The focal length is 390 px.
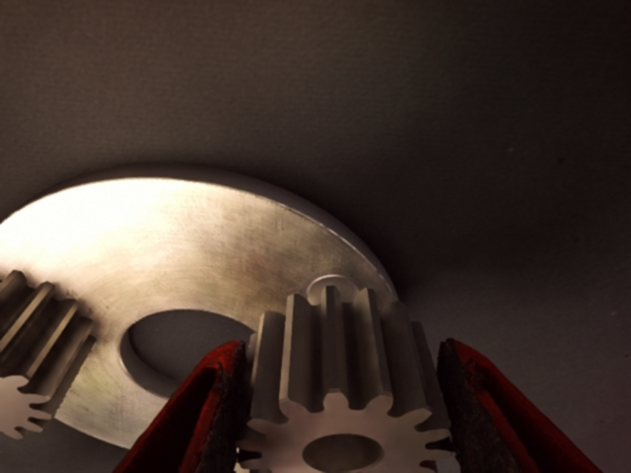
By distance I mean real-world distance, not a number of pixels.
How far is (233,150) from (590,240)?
0.102 metres

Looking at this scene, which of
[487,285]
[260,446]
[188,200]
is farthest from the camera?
[487,285]

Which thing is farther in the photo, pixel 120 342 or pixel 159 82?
pixel 120 342

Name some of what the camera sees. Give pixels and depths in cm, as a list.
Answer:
- metal planetary gear [348, 389]: 6.9 cm

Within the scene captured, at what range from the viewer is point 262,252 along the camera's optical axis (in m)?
0.103

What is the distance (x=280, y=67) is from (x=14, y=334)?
8.9 centimetres

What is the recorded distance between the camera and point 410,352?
0.076 metres

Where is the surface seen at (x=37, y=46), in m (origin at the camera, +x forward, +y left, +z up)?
(0.082, 0.058, 0.039)

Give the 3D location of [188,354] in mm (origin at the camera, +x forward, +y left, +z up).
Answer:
(140, 45, -42)

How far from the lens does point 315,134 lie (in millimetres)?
93

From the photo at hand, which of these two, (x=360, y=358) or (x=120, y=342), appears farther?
(x=120, y=342)

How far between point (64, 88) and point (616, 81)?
0.398 feet

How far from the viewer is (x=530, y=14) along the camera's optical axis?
79 mm

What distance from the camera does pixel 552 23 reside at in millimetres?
80

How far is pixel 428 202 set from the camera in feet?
0.342

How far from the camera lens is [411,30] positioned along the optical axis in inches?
3.16

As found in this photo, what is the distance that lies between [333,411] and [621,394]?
0.497ft

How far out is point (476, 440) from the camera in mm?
68
